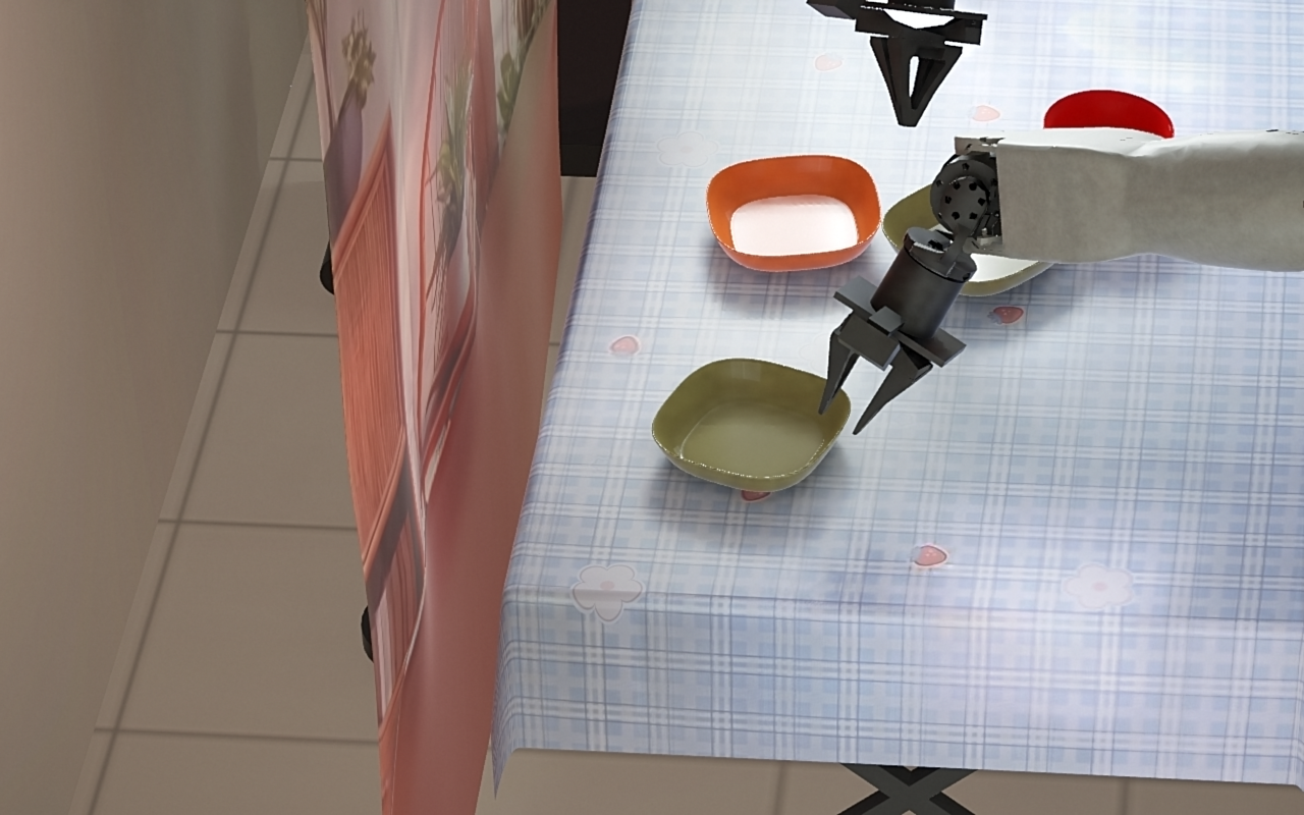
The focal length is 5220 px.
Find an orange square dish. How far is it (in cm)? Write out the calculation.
Pixel: (764, 222)
Edges: (709, 220), (881, 205)
Apparent span = √((881 - 709)² + (220 - 205)²) = 173 px
True span ≈ 14.6 cm
Depth = focal length · true span / apparent span = 5220 · 14.6 / 173 = 440.5 cm
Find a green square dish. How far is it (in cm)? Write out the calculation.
Pixel: (720, 415)
Edges: (667, 399), (830, 448)
Apparent span = √((830 - 667)² + (448 - 399)²) = 170 px
True span ≈ 13.8 cm
Depth = focal length · true span / apparent span = 5220 · 13.8 / 170 = 423.7 cm
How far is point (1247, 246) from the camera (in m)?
3.859
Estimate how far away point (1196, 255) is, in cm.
390.1
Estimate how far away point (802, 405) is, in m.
4.223
